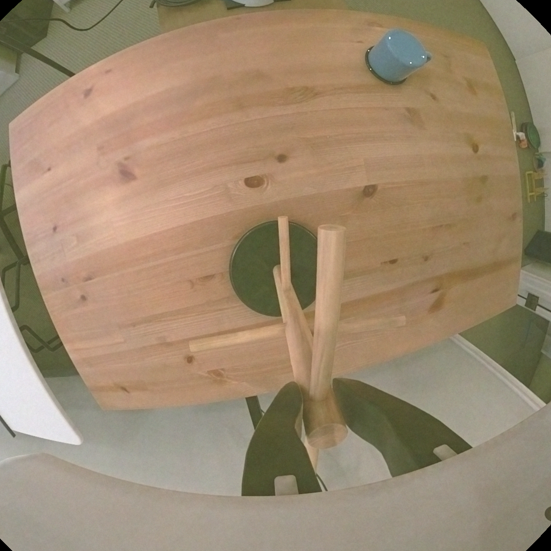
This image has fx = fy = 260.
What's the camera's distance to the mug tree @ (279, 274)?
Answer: 34.3 centimeters.
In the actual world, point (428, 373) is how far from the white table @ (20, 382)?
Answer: 132.4 centimeters.
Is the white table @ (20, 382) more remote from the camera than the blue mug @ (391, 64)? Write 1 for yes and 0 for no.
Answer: 1
